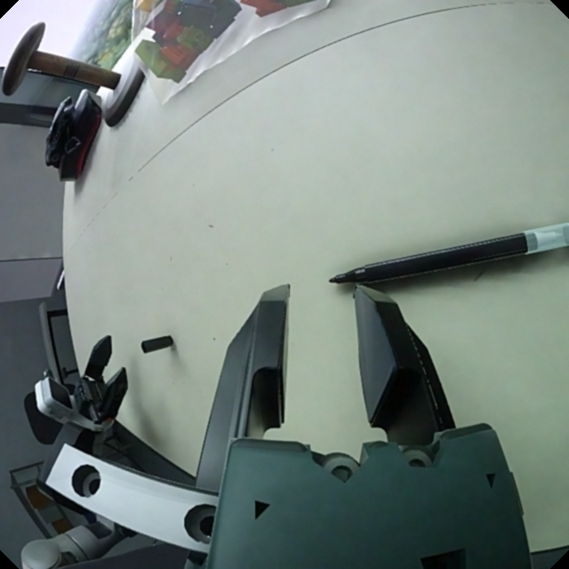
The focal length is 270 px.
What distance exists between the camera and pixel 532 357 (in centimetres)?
9.1

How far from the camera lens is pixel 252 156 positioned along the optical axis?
0.585ft

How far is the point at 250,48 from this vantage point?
17.2 centimetres

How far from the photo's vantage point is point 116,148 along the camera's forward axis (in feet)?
1.083

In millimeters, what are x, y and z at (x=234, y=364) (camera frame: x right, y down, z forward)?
(-13, 20, 64)

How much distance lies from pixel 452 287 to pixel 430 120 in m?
0.090

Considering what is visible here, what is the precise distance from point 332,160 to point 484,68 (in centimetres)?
11.5

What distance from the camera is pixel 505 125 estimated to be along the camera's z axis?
87mm

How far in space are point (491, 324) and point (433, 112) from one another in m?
0.116

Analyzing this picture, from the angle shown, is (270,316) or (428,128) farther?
(428,128)

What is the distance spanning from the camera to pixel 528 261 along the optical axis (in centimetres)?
9.1

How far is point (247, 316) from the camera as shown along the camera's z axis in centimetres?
19.2

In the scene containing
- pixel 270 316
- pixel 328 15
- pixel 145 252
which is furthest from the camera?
pixel 145 252

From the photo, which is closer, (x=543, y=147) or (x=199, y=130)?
(x=543, y=147)

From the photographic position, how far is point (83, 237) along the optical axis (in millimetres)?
446

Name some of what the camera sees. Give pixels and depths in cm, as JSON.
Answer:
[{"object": "black marker cap", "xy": [145, 344], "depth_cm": 22.6}, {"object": "stand", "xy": [133, 79], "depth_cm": 27.7}]

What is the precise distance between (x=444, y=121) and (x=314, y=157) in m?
0.081

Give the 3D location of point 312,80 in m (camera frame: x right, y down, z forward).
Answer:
(0.019, -0.139, 0.146)
